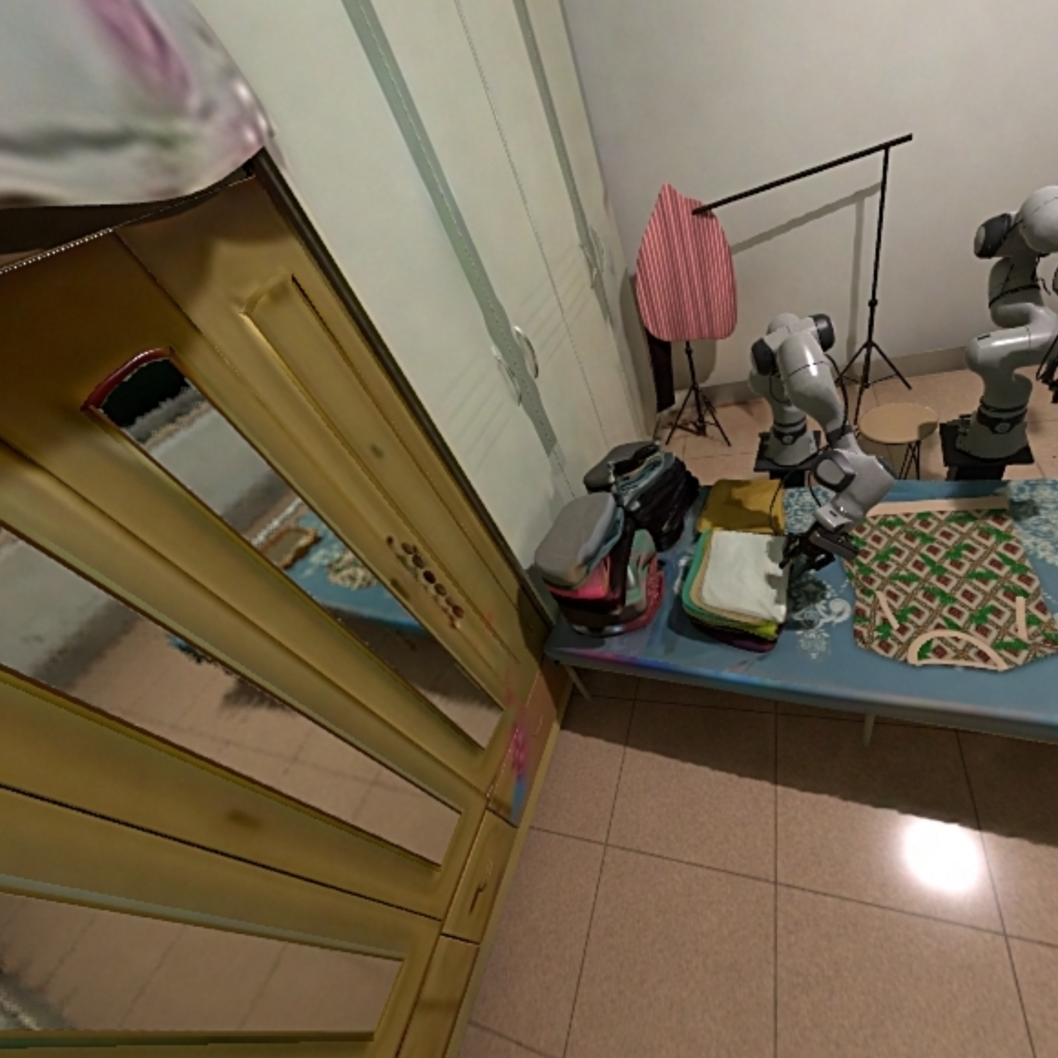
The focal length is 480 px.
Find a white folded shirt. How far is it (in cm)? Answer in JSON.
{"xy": [748, 571], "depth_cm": 140.0}
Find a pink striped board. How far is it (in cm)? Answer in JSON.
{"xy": [679, 298], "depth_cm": 228.3}
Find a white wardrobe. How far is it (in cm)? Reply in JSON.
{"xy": [529, 150], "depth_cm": 161.6}
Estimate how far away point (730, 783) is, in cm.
155.1
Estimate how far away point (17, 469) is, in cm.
57.1
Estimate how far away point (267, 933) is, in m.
0.827
